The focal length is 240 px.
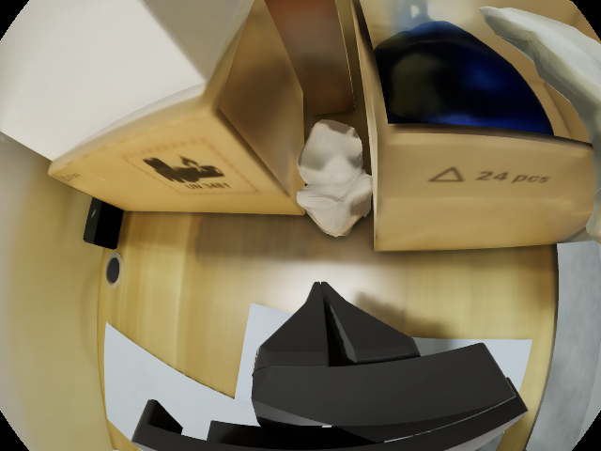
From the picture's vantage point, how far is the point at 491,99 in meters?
0.096

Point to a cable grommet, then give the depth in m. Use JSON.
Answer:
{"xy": [115, 272], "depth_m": 0.310}

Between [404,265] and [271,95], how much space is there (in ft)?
0.608

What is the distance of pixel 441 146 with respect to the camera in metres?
0.070

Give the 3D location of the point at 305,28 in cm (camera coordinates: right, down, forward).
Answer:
(0.4, -16.9, 16.1)

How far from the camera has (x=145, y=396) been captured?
235 millimetres

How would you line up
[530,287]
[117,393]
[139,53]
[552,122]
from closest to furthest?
[139,53]
[530,287]
[552,122]
[117,393]

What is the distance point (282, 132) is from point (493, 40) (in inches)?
11.94

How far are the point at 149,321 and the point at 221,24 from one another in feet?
1.107

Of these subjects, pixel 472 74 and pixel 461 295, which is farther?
pixel 461 295

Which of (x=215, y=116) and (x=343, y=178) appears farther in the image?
(x=343, y=178)

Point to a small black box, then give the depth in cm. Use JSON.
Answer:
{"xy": [104, 234], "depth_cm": 29.9}

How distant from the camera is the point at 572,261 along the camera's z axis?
594mm

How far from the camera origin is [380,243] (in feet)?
0.624

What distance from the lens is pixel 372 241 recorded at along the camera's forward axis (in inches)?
8.69

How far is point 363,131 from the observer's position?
0.255m

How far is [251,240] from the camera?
0.255 m

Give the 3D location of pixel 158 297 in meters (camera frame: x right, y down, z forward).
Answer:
(-0.186, 0.094, 0.272)

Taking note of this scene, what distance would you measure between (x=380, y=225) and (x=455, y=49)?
136mm

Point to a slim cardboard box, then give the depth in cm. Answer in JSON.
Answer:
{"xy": [313, 55], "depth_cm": 19.2}
